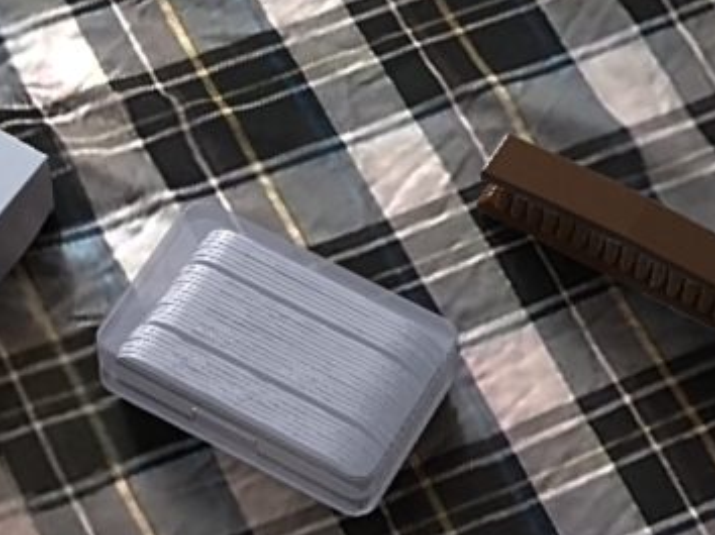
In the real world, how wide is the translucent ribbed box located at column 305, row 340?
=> 0.054 meters
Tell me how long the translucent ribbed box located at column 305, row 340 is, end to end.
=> 0.081 meters
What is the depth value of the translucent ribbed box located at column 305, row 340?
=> 0.668 meters
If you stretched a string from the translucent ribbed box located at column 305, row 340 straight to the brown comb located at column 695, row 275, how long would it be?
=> 0.099 meters
